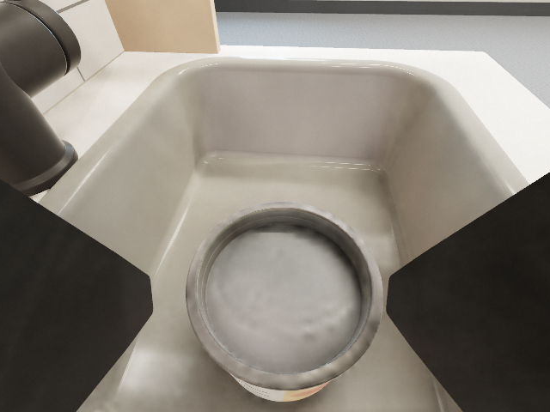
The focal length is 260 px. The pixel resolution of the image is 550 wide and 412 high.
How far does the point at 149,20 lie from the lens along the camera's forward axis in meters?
0.18

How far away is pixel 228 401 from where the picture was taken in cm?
10.9

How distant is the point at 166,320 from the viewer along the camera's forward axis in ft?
0.43

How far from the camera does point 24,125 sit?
3.58 inches

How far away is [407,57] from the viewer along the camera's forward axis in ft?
0.62

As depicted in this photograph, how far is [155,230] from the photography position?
147mm

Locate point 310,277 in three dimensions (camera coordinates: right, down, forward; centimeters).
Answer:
(1.3, 2.7, 9.8)

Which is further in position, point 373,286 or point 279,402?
point 279,402

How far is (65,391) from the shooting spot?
4.5 centimetres

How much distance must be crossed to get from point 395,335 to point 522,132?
11.4cm

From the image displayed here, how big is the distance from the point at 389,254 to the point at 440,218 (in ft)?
0.12

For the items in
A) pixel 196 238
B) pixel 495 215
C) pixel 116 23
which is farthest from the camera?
pixel 116 23

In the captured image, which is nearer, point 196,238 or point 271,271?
point 271,271

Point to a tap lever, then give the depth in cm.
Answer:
(68,40), 10.7 cm

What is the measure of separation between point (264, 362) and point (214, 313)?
0.074 feet

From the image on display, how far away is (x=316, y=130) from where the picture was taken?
0.20 meters

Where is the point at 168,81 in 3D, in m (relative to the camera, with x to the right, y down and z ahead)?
(-0.064, -0.075, 0.156)

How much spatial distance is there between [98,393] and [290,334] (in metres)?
0.09
